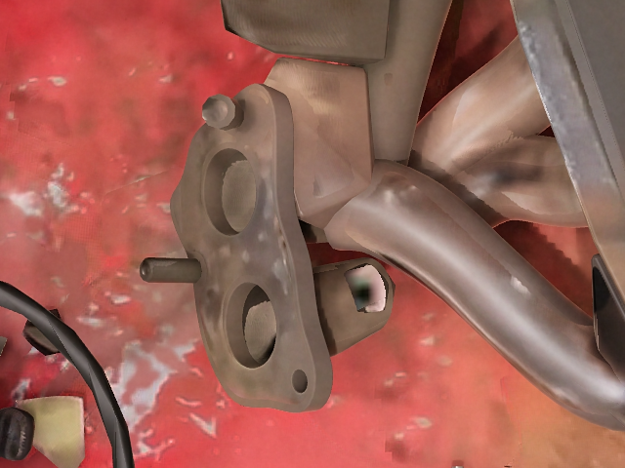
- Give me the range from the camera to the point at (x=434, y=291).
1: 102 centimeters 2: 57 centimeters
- 2
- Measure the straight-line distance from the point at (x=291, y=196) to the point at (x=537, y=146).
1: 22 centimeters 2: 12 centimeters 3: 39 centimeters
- 2
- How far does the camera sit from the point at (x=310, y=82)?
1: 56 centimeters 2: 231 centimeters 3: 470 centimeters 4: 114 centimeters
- 1
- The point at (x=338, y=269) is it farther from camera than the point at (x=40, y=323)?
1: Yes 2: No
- 1
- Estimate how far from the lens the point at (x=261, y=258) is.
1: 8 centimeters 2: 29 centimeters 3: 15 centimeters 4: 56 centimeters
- 4
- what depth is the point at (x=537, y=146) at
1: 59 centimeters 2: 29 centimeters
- 1
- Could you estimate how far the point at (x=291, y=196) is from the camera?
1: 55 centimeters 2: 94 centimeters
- 1
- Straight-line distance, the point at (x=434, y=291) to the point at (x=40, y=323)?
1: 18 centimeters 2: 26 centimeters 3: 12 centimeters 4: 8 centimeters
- 2
